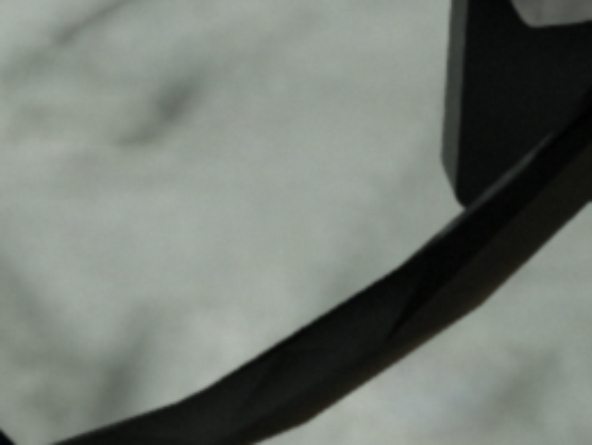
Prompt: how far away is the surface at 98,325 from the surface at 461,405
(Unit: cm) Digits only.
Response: 4.3

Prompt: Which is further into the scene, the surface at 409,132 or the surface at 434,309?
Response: surface at 409,132

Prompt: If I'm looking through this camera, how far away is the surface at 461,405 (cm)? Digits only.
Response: 55.5

